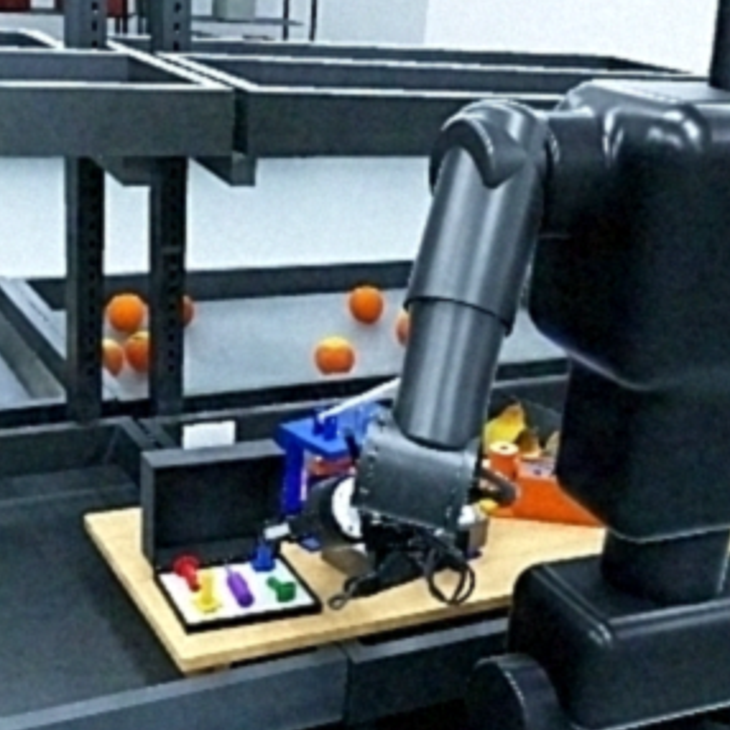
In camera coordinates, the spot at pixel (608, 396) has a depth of one hundred twelve centimetres.
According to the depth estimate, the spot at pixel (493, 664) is one hundred twenty-one centimetres from the camera.
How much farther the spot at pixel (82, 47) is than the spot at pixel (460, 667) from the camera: thirty-three centimetres.
